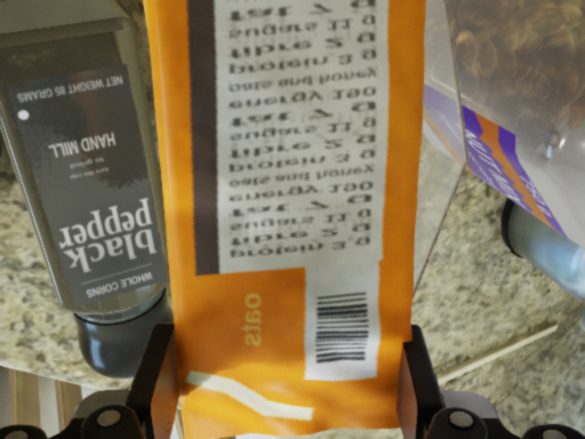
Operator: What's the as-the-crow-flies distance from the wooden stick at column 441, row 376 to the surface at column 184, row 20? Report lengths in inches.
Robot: 17.7
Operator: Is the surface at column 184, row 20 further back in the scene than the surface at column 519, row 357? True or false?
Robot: false
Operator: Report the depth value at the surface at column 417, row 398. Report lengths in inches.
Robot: 5.5
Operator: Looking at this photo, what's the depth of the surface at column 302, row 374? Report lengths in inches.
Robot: 6.5
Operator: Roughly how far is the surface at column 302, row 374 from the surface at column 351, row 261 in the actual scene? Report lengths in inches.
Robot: 1.4
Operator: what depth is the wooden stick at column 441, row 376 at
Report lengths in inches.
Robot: 20.0
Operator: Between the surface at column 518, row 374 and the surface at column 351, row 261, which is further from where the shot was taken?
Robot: surface at column 518, row 374
